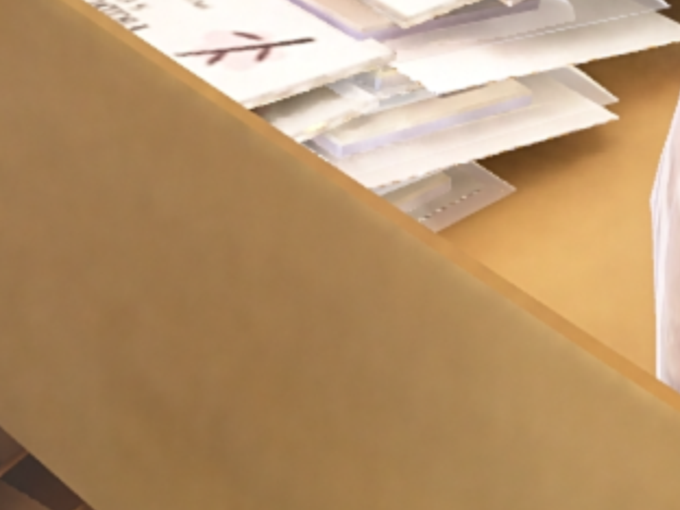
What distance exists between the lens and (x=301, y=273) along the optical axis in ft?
0.70

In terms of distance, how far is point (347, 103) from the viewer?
1.055ft

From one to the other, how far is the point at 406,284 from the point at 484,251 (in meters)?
0.12

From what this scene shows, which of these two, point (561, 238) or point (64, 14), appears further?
point (561, 238)

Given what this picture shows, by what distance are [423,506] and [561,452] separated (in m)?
0.03

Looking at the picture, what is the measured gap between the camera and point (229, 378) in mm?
237

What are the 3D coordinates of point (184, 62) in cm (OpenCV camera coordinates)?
(-2.0, -2.5, 32.2)

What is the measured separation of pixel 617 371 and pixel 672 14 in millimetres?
195

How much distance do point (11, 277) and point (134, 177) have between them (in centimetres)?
4.6

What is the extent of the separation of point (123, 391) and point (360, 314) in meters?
0.06

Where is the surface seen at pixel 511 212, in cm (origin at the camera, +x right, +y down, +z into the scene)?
(2.3, -0.6, 32.8)

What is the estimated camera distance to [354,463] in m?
0.22

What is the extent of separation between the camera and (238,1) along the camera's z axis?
33.8 cm

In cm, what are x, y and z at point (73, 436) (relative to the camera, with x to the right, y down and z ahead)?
(-3.1, 2.1, 28.4)

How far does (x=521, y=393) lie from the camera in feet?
0.62

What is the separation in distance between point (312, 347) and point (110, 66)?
0.105 ft

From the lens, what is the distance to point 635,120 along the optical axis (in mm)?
343

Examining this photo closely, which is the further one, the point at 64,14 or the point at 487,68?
the point at 487,68

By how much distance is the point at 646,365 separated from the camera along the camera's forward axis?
30.0cm

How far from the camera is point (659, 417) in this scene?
0.576ft
